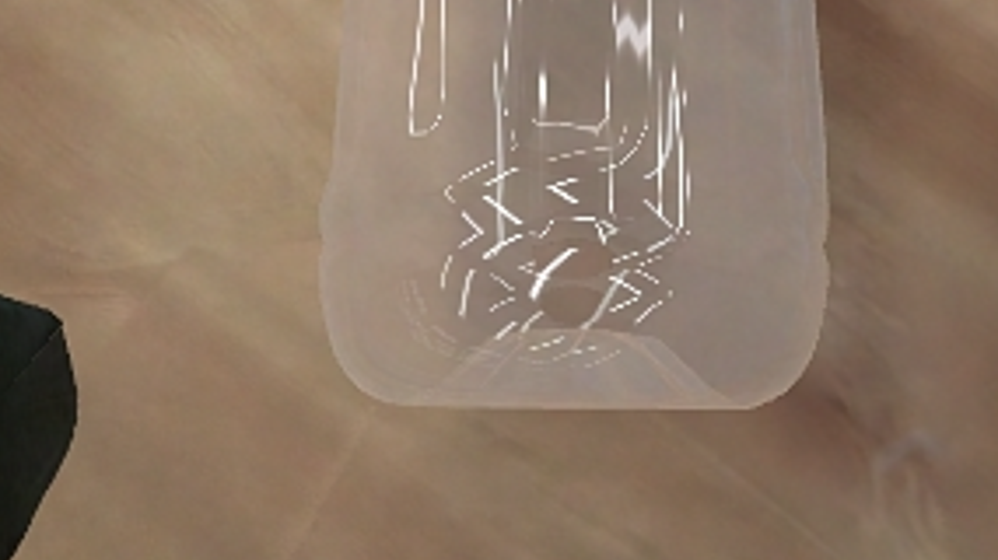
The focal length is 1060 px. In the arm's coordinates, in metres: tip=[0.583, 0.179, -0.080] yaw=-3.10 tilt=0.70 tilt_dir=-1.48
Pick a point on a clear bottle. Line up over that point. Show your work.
Clear bottle: pixel (579, 180)
Going straight down, the gripper lands at: (556, 298)
Gap right in the image ≈ 0.002 m
Gap up in the image ≈ 0.012 m
Image right, in the arm's axes = (cos(yaw), sin(yaw)) = (cos(-3.10), sin(-3.10)) = (-0.999, -0.042)
Image up, in the arm's axes = (-sin(yaw), cos(yaw)) = (0.042, -0.999)
Move = gap right × image right + gap up × image up = 0.002 × (-0.999, -0.042) + 0.012 × (0.042, -0.999) = (-0.001, -0.012) m
New position = tip + move = (0.583, 0.179) + (-0.001, -0.012) = (0.582, 0.167) m
Length of the move = √((-0.001)² + (-0.012)²) = 0.012 m
Lined up already (within 0.02 m)? 0.012 < 0.02, so yes
